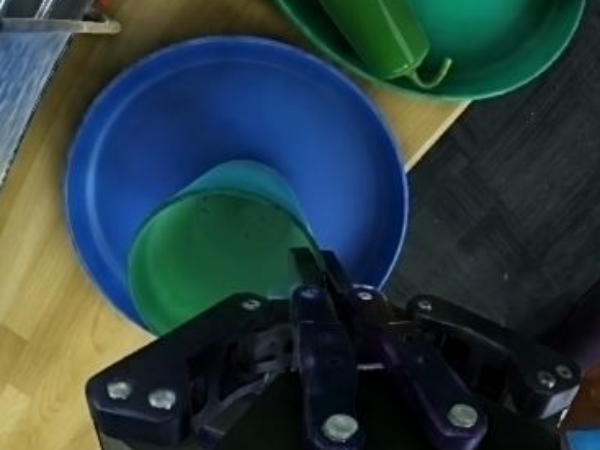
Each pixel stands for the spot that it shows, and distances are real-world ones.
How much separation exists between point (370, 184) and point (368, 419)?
0.536 feet

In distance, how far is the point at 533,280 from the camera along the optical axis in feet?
3.949

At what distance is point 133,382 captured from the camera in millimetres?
77

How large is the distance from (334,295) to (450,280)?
3.735ft

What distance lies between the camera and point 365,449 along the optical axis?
2.79 inches

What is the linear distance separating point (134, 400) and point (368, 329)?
63mm

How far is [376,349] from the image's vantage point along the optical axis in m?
0.101

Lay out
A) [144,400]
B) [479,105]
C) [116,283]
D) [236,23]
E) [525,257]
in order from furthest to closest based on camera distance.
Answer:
[525,257], [479,105], [116,283], [236,23], [144,400]

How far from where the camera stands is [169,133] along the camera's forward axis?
0.684 ft

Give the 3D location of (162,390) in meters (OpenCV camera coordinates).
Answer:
(-0.027, 0.033, 0.076)

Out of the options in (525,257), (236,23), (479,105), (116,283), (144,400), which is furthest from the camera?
(525,257)

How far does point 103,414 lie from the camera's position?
0.069 metres

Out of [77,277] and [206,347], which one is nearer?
[206,347]

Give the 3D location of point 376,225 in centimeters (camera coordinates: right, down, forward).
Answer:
(4.4, 0.0, 23.8)

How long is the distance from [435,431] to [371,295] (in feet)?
0.193

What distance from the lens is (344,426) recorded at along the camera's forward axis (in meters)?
0.068

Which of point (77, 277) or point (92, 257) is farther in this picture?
point (77, 277)

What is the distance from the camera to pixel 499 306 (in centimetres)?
123.5

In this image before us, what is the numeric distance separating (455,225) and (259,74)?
1.011 m

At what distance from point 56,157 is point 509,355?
0.238 m

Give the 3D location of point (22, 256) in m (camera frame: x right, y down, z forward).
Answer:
(-0.185, 0.019, 0.235)

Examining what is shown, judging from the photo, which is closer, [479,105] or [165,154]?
[165,154]

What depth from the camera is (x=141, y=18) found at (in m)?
0.185
